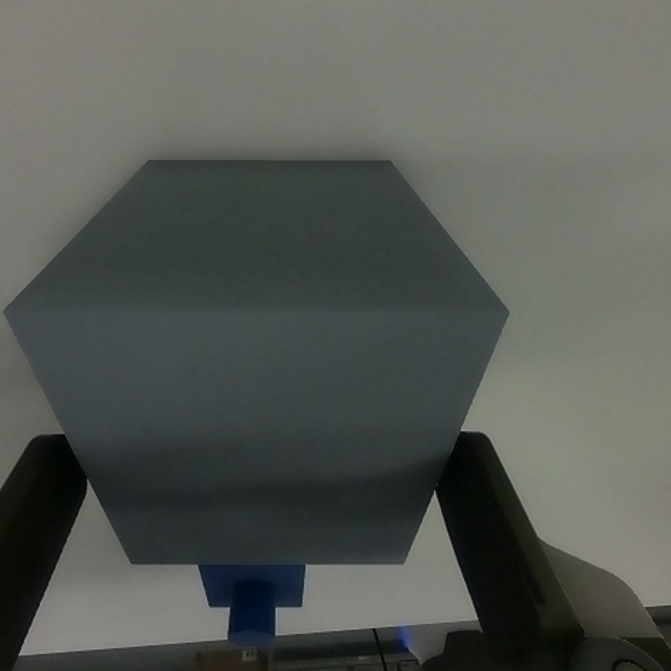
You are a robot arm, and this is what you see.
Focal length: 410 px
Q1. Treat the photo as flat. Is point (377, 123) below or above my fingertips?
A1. Above.

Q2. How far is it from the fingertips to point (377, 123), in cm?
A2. About 9.8 cm.

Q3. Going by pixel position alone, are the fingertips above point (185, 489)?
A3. Yes.

